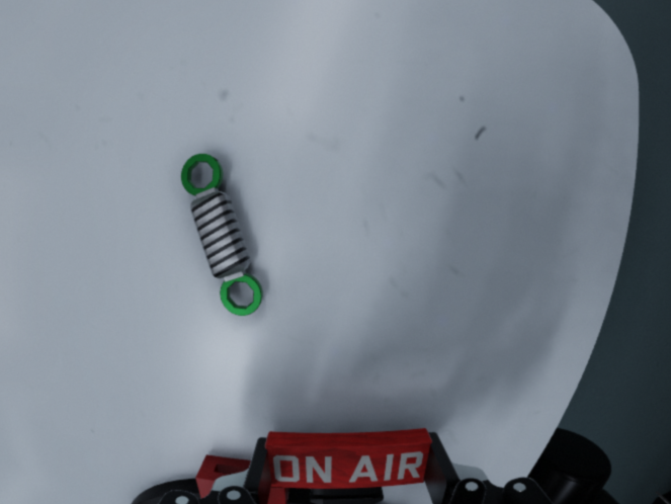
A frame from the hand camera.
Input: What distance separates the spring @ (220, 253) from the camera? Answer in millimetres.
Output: 127 mm
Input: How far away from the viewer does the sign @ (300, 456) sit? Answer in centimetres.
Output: 12.6 cm
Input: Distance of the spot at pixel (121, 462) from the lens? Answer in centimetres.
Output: 15.2 cm
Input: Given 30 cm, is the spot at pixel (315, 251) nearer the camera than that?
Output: Yep
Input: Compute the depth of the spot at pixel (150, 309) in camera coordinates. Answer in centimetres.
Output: 14.1 cm
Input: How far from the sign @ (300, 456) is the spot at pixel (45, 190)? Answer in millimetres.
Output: 189 mm
